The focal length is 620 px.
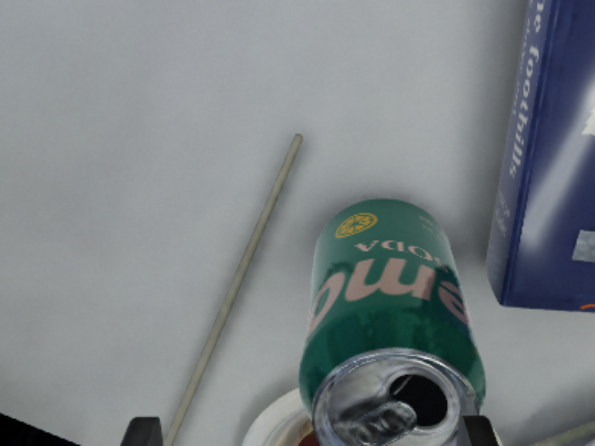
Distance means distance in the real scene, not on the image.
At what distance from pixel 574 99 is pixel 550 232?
53 mm

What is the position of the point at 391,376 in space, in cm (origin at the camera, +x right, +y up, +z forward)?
(3.0, -4.9, 19.2)

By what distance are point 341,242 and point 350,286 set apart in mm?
43

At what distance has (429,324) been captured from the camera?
19.4 centimetres

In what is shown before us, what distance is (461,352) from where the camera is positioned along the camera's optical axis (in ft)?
0.637

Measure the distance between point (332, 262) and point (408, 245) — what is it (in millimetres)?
31

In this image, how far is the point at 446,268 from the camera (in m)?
0.242

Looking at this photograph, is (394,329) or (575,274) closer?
(394,329)

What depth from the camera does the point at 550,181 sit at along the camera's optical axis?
24.0 cm

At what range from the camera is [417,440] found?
20.2 cm

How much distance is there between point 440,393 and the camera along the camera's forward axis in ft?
0.762

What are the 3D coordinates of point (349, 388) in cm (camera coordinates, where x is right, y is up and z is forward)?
(1.7, -5.3, 19.6)

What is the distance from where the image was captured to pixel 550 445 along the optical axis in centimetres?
32.1

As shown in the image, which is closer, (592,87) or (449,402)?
(449,402)

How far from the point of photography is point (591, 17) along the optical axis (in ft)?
0.706

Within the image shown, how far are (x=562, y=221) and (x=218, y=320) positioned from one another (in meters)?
0.174

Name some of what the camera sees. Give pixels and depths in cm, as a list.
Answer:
- green soda can (400, 293): 20.5 cm
- wooden stick (229, 302): 31.7 cm

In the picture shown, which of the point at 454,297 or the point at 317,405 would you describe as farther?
the point at 454,297
